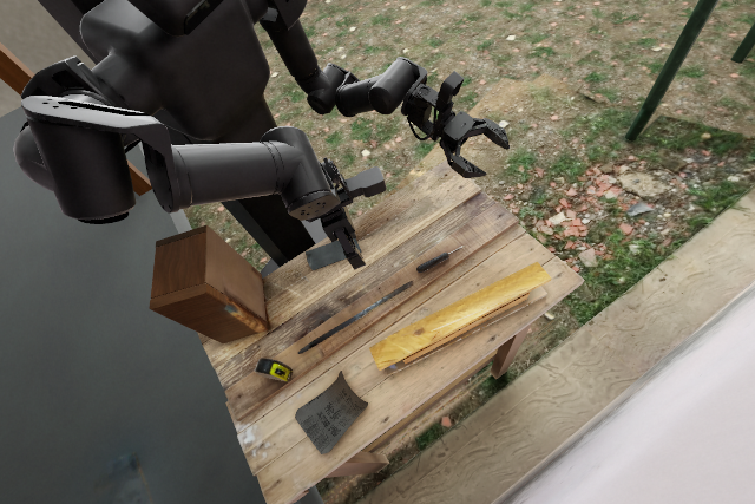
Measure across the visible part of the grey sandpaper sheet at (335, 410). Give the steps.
Physical size ≈ 13.7 cm
Opposite edges: (308, 435), (354, 393)
Size in the image = sqrt((354 - 308)^2 + (435 - 393)^2) = 62 px
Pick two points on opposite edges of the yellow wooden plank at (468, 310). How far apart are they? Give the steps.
Physical size ≈ 43.6 cm
Opposite edges: (374, 358), (546, 272)
Size in the image = sqrt((546 - 374)^2 + (358 - 272)^2) = 192 px
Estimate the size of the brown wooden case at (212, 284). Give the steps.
Physical size ≈ 27.7 cm
Opposite edges: (151, 291), (261, 279)
Size in the image = sqrt((261 - 151)^2 + (291 - 279)^2) = 111 px
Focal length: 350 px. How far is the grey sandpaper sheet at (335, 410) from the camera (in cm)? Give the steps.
Distance from the camera = focal length * physical size / size in the image = 350 * 13.7 / 62 = 77.3 cm
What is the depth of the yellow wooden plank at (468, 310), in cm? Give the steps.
Distance from the camera = focal length * physical size / size in the image = 350 * 43.6 / 192 = 79.5 cm
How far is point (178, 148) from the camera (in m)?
0.432
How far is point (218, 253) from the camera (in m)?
0.804
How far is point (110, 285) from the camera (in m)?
2.068
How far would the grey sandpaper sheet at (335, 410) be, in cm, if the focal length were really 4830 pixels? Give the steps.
Distance from the camera = focal length * physical size / size in the image = 4830 * 13.7 / 62 = 1067.3 cm
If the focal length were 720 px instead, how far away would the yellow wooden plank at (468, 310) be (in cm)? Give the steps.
Distance from the camera = focal length * physical size / size in the image = 720 * 43.6 / 192 = 163.5 cm
